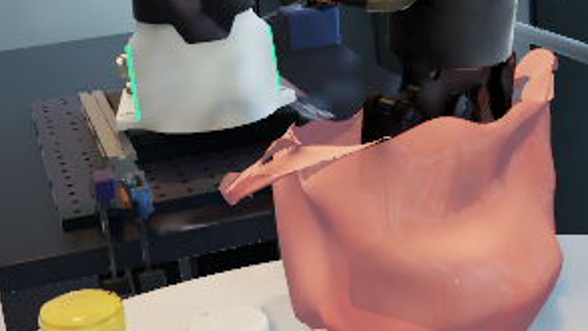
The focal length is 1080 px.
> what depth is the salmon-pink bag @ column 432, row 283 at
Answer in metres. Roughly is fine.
0.58
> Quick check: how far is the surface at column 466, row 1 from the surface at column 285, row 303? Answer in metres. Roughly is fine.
0.26
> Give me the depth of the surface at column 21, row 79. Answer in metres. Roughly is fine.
1.55
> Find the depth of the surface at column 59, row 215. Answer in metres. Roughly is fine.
0.98
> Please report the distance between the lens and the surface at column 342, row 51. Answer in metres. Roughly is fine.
1.53
